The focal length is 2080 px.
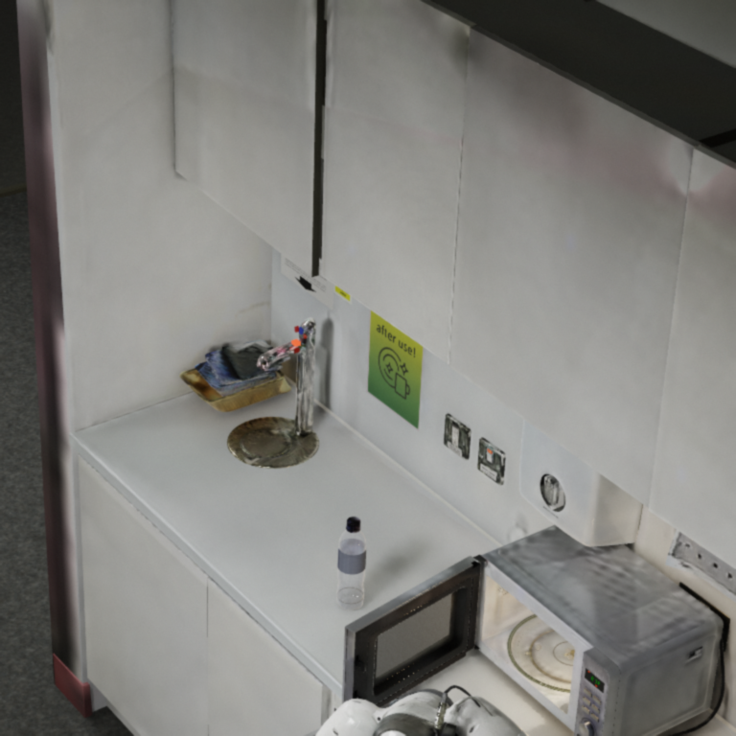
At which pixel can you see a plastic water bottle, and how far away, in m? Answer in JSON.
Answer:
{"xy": [353, 591], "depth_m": 4.475}

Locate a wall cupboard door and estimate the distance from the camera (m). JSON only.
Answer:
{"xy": [530, 276], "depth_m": 3.851}

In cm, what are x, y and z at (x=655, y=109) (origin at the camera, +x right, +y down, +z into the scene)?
(48.5, -43.5, 350.2)

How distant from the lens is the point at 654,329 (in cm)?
360.2

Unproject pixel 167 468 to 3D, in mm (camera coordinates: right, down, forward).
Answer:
(-477, 238, 4941)

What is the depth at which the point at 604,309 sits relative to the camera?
145.63 inches

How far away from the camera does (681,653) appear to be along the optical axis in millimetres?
4077

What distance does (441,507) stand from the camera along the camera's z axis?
15.897 ft

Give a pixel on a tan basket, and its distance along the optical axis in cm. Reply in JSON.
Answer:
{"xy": [281, 384], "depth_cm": 517.9}

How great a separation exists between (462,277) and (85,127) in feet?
3.616

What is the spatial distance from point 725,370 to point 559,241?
0.440m

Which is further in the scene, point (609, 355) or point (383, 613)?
point (383, 613)

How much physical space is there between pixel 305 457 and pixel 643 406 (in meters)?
1.460

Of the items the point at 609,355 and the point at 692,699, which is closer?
the point at 609,355

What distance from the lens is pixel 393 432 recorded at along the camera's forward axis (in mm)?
4962

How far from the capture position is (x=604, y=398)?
3.774m

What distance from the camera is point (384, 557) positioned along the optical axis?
4672 mm

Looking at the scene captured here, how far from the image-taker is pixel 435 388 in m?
4.758

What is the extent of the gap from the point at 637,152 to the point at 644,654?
1.056 meters

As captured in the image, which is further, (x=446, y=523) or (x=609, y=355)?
(x=446, y=523)
